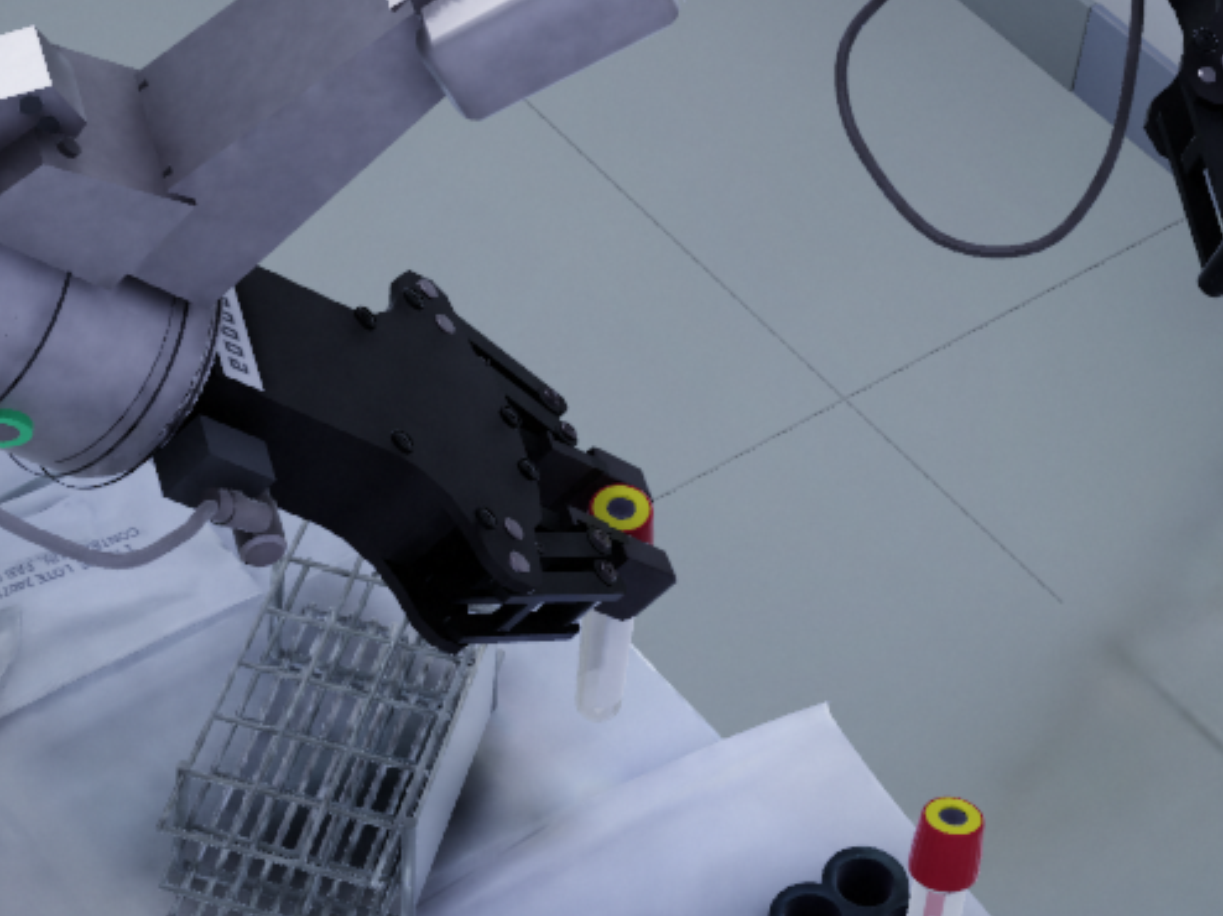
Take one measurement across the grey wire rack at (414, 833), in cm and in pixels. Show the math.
True span: about 6.6 cm
Opposite edges: (210, 715), (452, 808)
Span in pixels = sqrt((452 - 210)^2 + (808 - 715)^2) = 259 px
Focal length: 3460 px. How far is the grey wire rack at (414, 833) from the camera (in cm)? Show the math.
Distance from the camera = focal length * true span / span in pixels = 3460 * 6.6 / 259 = 88.2 cm
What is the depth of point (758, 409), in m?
2.087
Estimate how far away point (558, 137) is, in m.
2.239
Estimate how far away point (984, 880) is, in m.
1.863
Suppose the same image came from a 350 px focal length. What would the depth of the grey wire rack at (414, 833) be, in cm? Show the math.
Distance from the camera = focal length * true span / span in pixels = 350 * 6.6 / 259 = 8.9 cm
